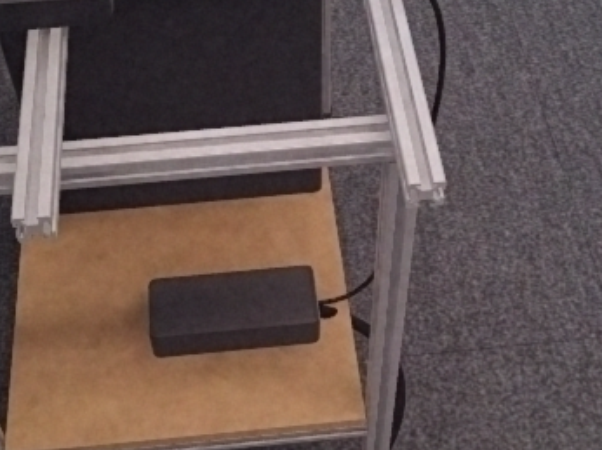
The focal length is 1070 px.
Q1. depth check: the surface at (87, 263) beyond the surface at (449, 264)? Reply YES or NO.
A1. NO

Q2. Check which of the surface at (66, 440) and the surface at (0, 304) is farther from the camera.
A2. The surface at (0, 304)

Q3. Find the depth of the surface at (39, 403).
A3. 33.9 inches

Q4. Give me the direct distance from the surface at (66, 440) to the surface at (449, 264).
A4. 18.6 inches

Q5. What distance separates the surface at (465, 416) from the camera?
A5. 40.8 inches

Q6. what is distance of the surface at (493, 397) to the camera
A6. 41.3 inches

